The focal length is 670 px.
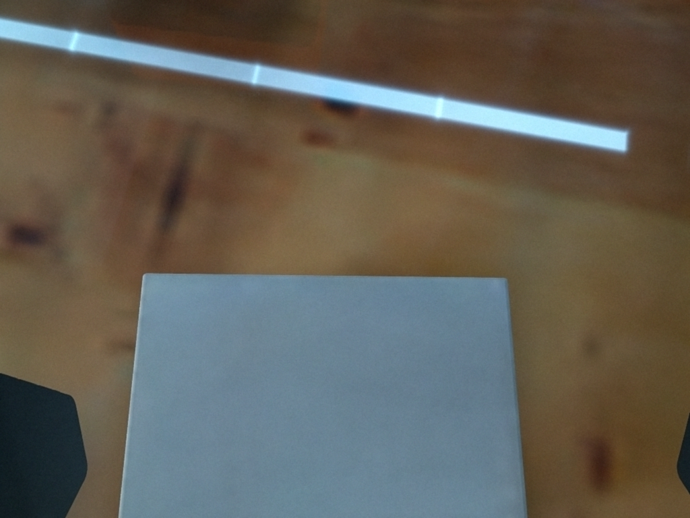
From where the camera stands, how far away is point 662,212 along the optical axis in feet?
0.597

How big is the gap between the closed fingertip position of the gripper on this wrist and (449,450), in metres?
0.022

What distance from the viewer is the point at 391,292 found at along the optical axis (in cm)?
10.7

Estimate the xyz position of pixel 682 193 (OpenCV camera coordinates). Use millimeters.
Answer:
(92, -18, 184)

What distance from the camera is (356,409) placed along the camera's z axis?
10.1 cm

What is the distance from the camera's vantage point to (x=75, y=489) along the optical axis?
0.080m

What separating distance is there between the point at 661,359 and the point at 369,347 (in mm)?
100

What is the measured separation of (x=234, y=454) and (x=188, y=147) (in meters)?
0.105

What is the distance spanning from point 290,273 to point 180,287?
66 mm

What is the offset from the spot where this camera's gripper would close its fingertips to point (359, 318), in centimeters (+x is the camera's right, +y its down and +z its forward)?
(-0.2, -1.1, 2.4)

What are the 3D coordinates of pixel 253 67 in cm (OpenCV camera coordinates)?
(-2.6, -5.4, 19.1)

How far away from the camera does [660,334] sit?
17.1 centimetres

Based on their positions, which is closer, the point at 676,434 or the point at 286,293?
the point at 286,293

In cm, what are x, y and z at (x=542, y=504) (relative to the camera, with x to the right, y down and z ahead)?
(4.6, 5.7, 15.6)

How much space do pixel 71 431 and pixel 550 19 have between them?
179mm

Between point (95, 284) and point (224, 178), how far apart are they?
0.140 feet

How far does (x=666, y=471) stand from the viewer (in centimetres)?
16.0

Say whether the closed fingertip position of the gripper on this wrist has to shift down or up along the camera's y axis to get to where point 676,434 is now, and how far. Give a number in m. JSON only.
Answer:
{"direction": "down", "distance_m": 0.021}

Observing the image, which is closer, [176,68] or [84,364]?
[84,364]

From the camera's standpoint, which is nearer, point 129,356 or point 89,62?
point 129,356

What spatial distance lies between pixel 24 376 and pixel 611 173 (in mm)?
160

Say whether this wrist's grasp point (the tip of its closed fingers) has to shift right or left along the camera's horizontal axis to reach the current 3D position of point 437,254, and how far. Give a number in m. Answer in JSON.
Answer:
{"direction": "right", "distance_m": 0.019}

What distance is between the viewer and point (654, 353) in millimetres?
169

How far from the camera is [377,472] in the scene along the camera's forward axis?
0.098 m

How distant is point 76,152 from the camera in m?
0.180

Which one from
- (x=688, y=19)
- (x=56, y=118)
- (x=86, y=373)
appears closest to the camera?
(x=86, y=373)

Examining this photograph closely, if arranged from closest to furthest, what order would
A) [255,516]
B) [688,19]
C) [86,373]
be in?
[255,516] → [86,373] → [688,19]
